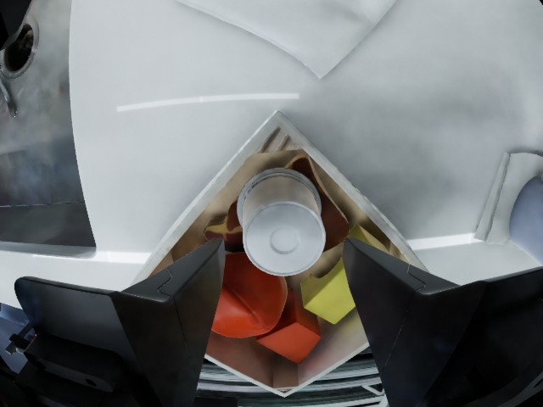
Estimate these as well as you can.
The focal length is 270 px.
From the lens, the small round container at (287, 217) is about 11.7 cm away.
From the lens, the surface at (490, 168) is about 17.2 cm away.
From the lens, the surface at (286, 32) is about 13.9 cm away.
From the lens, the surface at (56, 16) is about 25.6 cm away.
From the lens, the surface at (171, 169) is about 17.0 cm away.
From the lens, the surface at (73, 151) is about 32.3 cm away.
